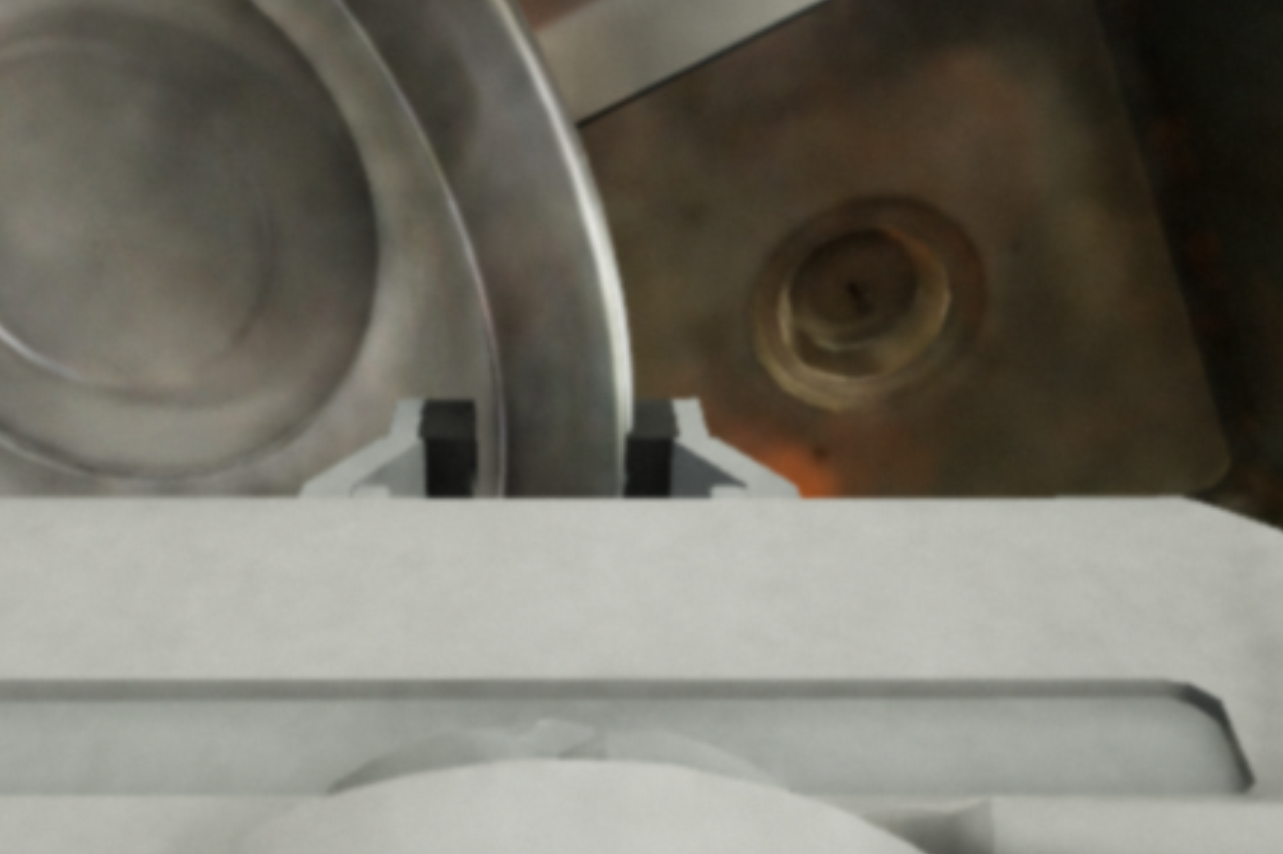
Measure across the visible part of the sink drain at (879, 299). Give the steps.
Real span ≈ 8.3 cm
Edges: (782, 324), (947, 283)
Apparent span = √((947 - 782)² + (324 - 283)²) = 170 px
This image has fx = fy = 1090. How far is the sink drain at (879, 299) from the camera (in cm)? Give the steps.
Depth = focal length · real span / apparent span = 1090 · 8.3 / 170 = 53.2 cm
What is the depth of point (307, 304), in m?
0.300
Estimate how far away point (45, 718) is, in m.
0.118
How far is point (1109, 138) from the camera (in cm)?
49.5
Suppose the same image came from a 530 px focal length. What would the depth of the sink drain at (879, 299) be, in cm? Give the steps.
Depth = focal length · real span / apparent span = 530 · 8.3 / 170 = 25.9 cm
